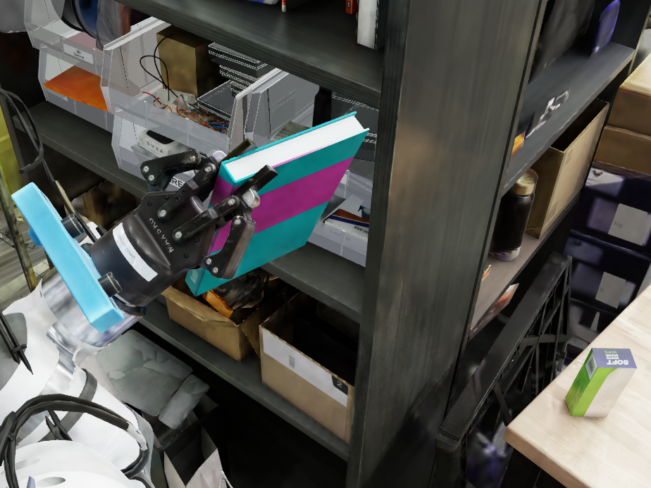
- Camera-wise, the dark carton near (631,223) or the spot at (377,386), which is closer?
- the spot at (377,386)
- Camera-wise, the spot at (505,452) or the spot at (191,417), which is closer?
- the spot at (191,417)
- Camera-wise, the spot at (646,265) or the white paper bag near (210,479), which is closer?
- the white paper bag near (210,479)
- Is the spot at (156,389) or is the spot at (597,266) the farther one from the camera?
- the spot at (597,266)
